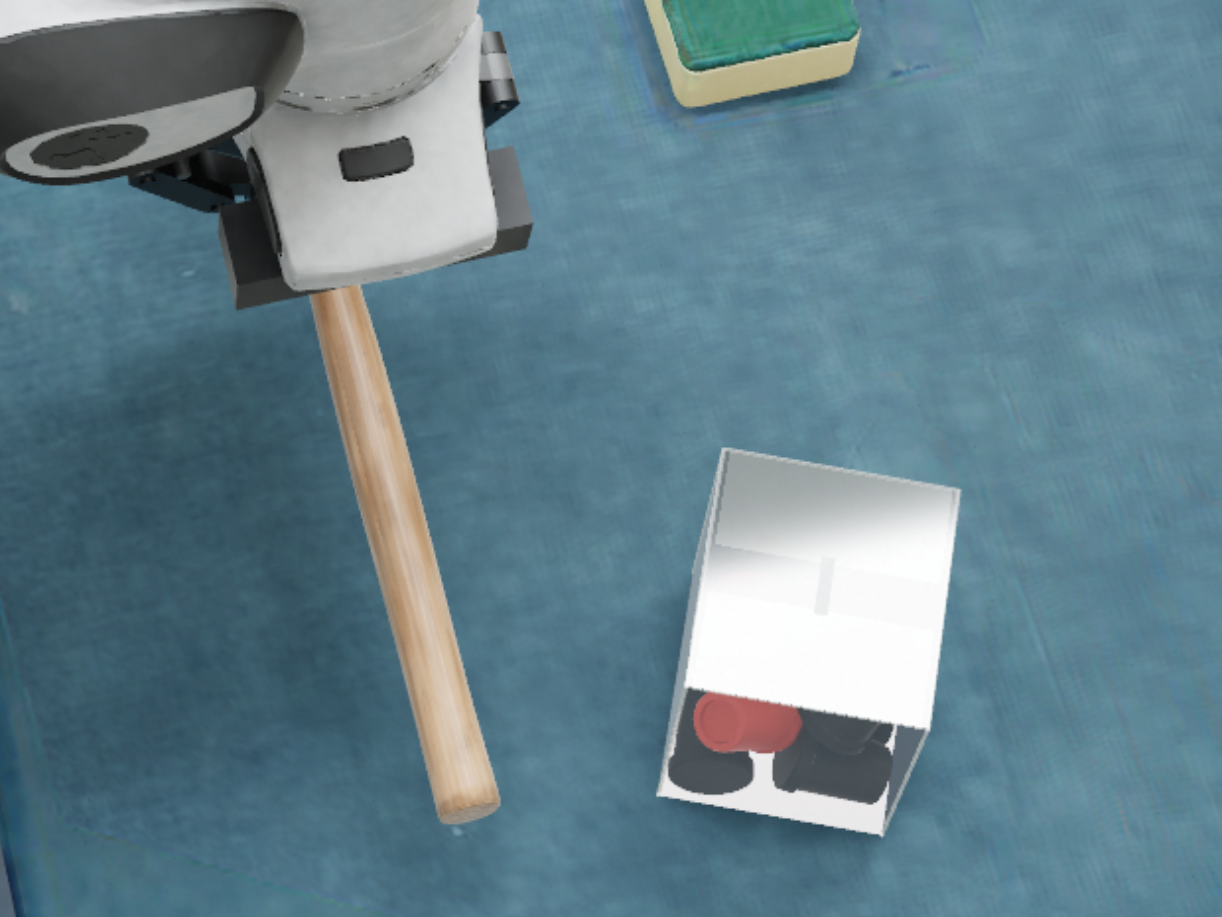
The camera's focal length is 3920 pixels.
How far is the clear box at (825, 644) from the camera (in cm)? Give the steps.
True size ≈ 8.6 cm
Edge pixels: (686, 620), (938, 664)
Size in the image = sqrt((938 - 686)^2 + (664 - 620)^2) = 256 px
Depth = focal length * true size / size in the image = 3920 * 8.6 / 256 = 131.7 cm
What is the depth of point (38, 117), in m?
1.032
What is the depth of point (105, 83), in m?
1.030
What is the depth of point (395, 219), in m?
1.135
